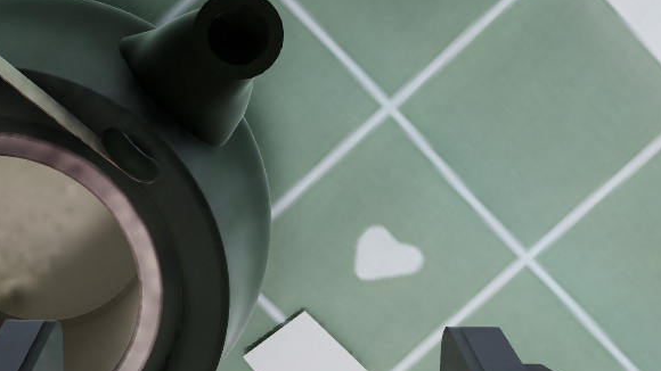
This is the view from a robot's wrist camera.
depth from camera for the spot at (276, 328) 269mm.
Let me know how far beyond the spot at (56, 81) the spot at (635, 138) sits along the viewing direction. 79mm.
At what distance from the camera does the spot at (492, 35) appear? 255mm.
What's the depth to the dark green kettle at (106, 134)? 185mm.
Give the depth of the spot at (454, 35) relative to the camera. 254mm.
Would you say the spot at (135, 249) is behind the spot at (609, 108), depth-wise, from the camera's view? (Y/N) N.
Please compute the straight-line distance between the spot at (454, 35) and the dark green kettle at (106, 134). 96mm.
